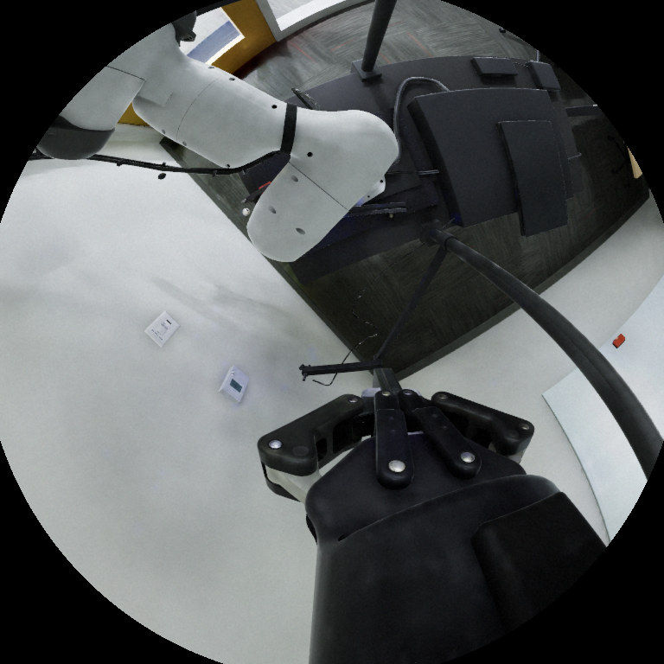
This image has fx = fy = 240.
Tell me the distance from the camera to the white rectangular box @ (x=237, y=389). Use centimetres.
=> about 73.7 cm
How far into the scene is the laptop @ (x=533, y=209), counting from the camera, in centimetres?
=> about 45.2 cm
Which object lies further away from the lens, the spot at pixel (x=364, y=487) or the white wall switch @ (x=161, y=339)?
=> the white wall switch @ (x=161, y=339)
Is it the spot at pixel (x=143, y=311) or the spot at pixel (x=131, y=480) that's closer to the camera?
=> the spot at pixel (x=131, y=480)
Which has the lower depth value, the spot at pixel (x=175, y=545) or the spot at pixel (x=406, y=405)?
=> the spot at pixel (x=406, y=405)
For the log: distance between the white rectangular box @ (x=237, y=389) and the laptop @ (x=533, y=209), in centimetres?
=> about 107.8 cm
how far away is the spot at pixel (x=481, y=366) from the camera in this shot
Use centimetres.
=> about 157.1 cm
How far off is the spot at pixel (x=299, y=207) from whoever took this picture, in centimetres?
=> about 25.9 cm
